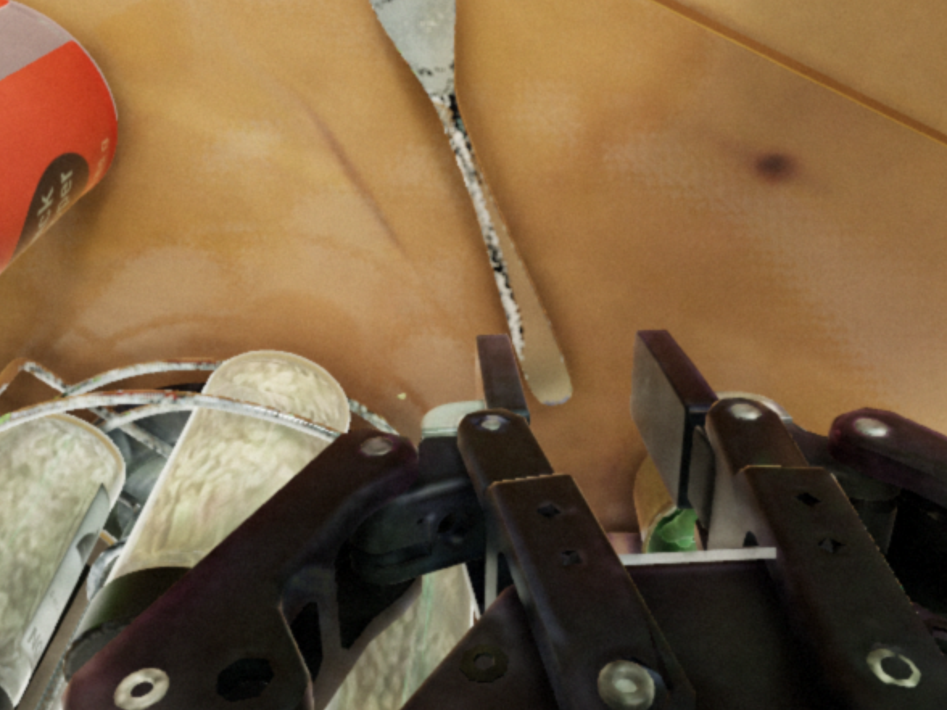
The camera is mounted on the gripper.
In the photo, pixel x=37, y=300 is found to the left of the gripper.
The forward offset of pixel x=37, y=300 from the gripper's fingertips along the gripper's axis is 7 cm.
The left/right displacement of the jar at x=4, y=546 relative to the tool tip is 14 cm to the left.
